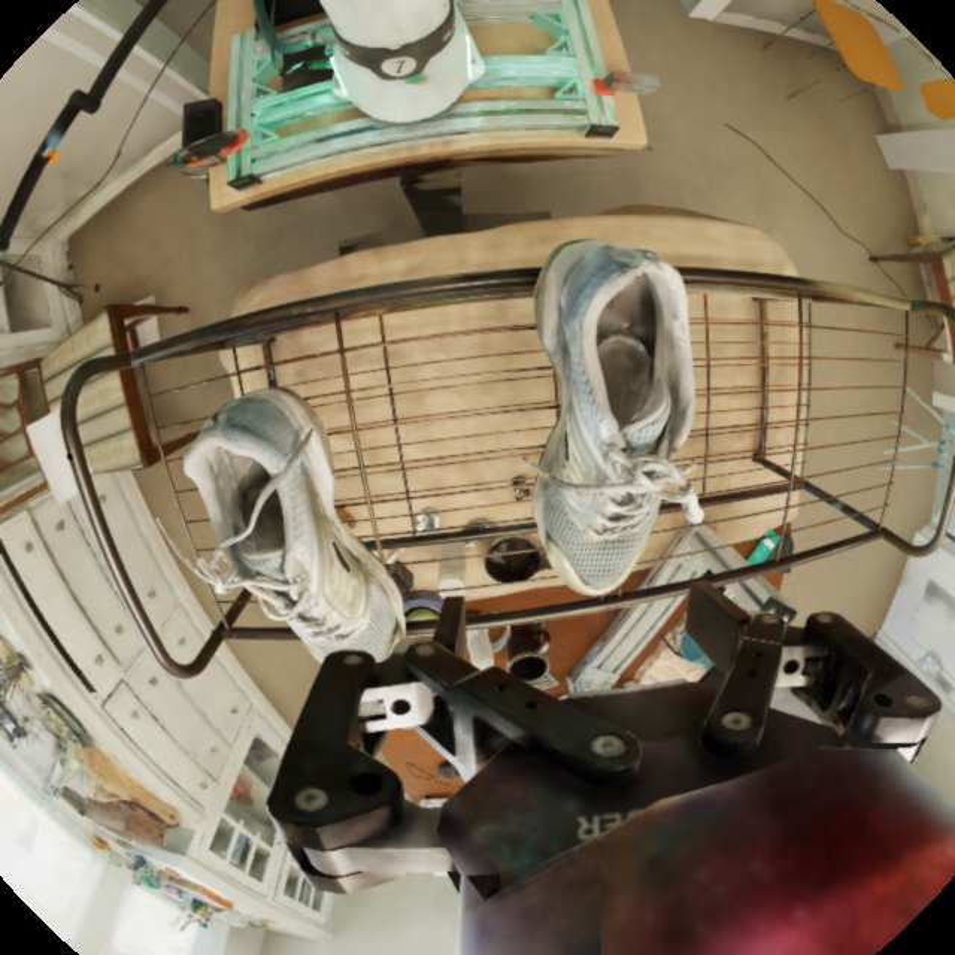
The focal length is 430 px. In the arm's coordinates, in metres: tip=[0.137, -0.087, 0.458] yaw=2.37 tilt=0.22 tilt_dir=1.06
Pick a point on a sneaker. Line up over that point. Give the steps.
Sneaker: pixel (621, 403)
Spot straight below the gripper: (492, 398)
Gap right in the picture ≈ 0.070 m
Gap up in the picture ≈ 0.051 m
Picture right, in the arm's axes = (cos(yaw), sin(yaw)) = (cos(2.37), sin(2.37)) = (-0.717, 0.697)
Picture up, in the arm's axes = (-sin(yaw), cos(yaw)) = (-0.697, -0.717)
Move = gap right · picture right + gap up · picture up = 0.070 · (-0.717, 0.697) + 0.051 · (-0.697, -0.717) = (-0.086, 0.012) m
Target = tip + move = (0.137, -0.087) + (-0.086, 0.012) = (0.051, -0.075) m
Length of the move = √((-0.086)² + 0.012²) = 0.087 m
Lined up already (within 0.02 m)? 0.087 ≥ 0.02, so no
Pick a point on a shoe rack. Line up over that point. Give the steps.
Shoe rack: pixel (472, 287)
Spot straight below the gripper: (492, 398)
Gap right in the picture ≈ -0.031 m
Gap up in the picture ≈ 0.134 m
Picture right, in the arm's axes = (cos(yaw), sin(yaw)) = (cos(2.37), sin(2.37)) = (-0.717, 0.697)
Picture up, in the arm's axes = (-sin(yaw), cos(yaw)) = (-0.697, -0.717)
Move = gap right · picture right + gap up · picture up = -0.031 · (-0.717, 0.697) + 0.134 · (-0.697, -0.717) = (-0.071, -0.118) m
Target = tip + move = (0.137, -0.087) + (-0.071, -0.118) = (0.066, -0.205) m
Length of the move = √((-0.071)² + (-0.118)²) = 0.138 m
Lined up already (within 0.02 m)? 0.138 ≥ 0.02, so no
